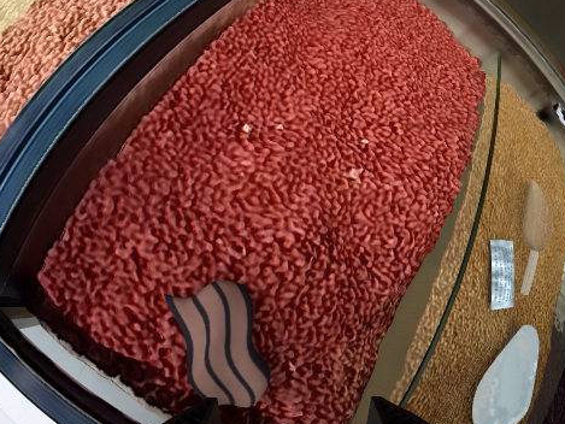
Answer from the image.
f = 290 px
**Question:** i need the depth for the wavy striped strip at (246, 380)
(A) 42.2 centimetres
(B) 75.7 centimetres
(C) 23.5 centimetres
**Answer:** C

**Question:** ok so the white scoop at (506, 393) and the clear plastic scoop at (540, 206), which one is further away from the camera in this shot
(A) the white scoop
(B) the clear plastic scoop
**Answer:** B

**Question:** What depth does the camera see the point at (123, 163) at?
(A) 27.2 centimetres
(B) 52.7 centimetres
**Answer:** A

**Question:** If I'm looking through this camera, how far away is the white printed packet at (501, 295)?
(A) 16.5 centimetres
(B) 31.2 centimetres
**Answer:** B

**Question:** Depth of the transparent divider at (436, 270) from the viewer?
(A) 31.1 centimetres
(B) 15.9 centimetres
**Answer:** A

**Question:** How far into the scene is the point at (53, 323), counting from the camera?
(A) 11.2 centimetres
(B) 2.9 centimetres
(C) 21.8 centimetres
(D) 5.7 centimetres
**Answer:** C

**Question:** So how far away from us is the point at (298, 31) in this picture?
(A) 63.6 centimetres
(B) 21.1 centimetres
(C) 36.6 centimetres
(D) 12.1 centimetres
**Answer:** C

